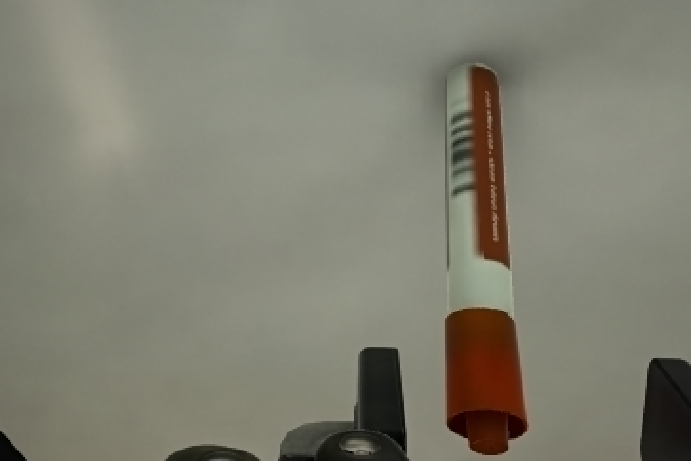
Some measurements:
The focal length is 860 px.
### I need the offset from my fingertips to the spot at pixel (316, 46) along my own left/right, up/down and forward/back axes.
0.045 metres left, 0.061 metres up, 0.114 metres forward

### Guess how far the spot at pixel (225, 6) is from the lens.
0.254 metres

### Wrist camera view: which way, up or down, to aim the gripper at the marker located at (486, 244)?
up

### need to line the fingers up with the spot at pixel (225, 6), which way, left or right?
left

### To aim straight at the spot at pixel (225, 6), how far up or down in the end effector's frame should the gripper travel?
0.074 metres up

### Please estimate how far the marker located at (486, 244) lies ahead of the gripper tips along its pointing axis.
0.064 metres

